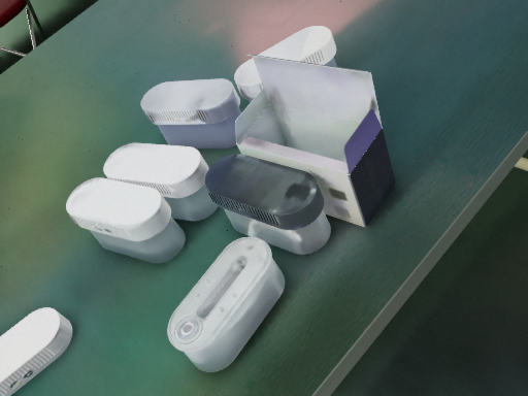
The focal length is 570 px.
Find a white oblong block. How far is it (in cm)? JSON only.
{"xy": [34, 353], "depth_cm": 72.0}
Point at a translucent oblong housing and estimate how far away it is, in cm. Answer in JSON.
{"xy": [231, 324], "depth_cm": 63.2}
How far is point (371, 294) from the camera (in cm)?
65.0
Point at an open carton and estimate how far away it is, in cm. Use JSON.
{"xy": [319, 116], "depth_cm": 73.1}
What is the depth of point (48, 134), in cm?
111.3
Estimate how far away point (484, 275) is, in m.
1.438
